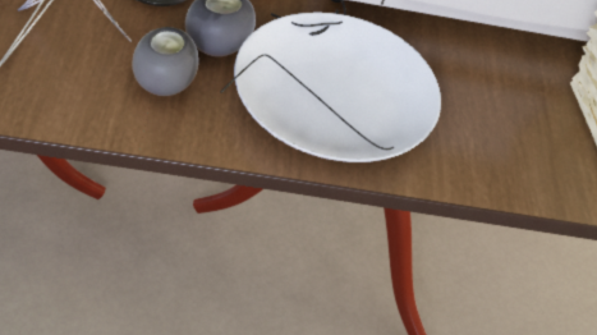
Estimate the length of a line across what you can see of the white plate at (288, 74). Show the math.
Real size ~ 22.3 cm
Opposite edges: (243, 44), (432, 130)
Size in the image = sqrt((432 - 243)**2 + (130 - 44)**2) = 208 px
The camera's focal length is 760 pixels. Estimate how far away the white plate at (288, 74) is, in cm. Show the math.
Distance from the camera = focal length * real size / size in the image = 760 * 22.3 / 208 = 81.5 cm
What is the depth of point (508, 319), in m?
1.59
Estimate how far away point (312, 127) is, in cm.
81.0
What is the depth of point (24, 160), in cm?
173.3
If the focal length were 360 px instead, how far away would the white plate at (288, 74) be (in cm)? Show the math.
Distance from the camera = focal length * real size / size in the image = 360 * 22.3 / 208 = 38.6 cm
